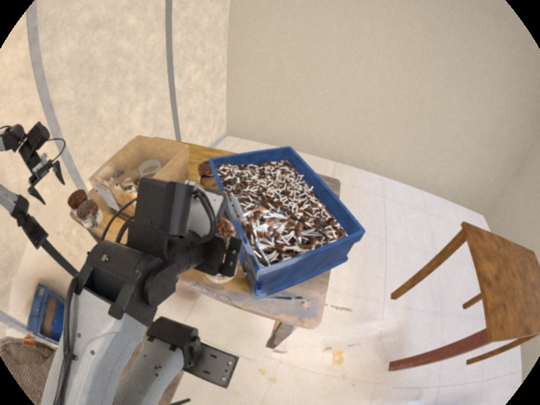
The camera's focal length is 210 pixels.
Input: As seen in the photo, which lies farther from the camera: the blue crate near (x=326, y=257) or pixel (x=115, y=359)?
Output: The blue crate near (x=326, y=257).
Input: As seen in the photo, which lies farther from the camera: pixel (x=238, y=215) or pixel (x=150, y=220)?
Output: Pixel (x=238, y=215).
Input: As seen in the photo, which lies farther from the camera: pixel (x=152, y=361) or pixel (x=170, y=144)?
Output: Pixel (x=170, y=144).
